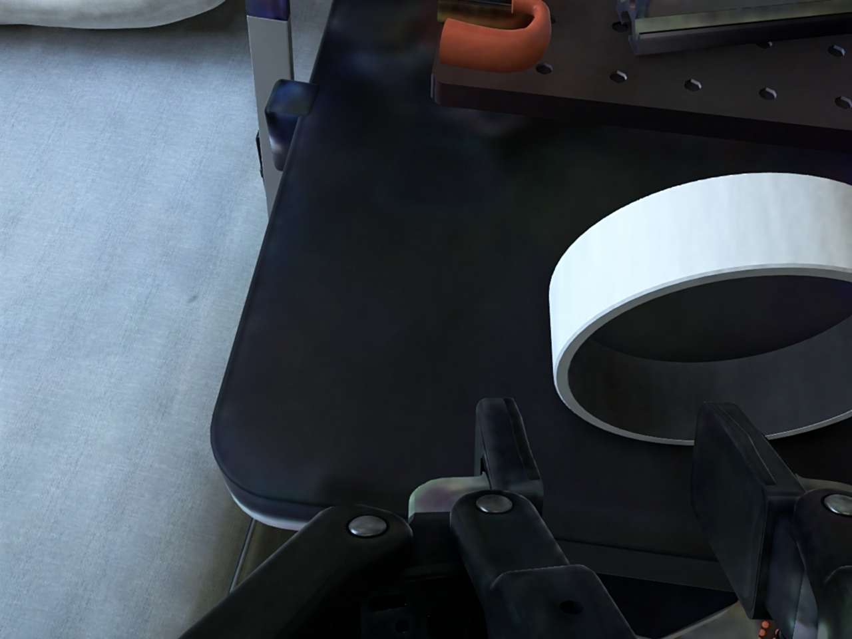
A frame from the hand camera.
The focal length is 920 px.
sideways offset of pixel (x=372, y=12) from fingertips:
Left by 54 mm
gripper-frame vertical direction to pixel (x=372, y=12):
Up
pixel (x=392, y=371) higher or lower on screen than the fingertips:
Higher
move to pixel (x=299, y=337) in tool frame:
Left by 71 mm, down by 12 mm and forward by 98 mm
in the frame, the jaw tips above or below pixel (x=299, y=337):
Below
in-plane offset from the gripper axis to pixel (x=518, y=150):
Left by 3 mm and up by 35 mm
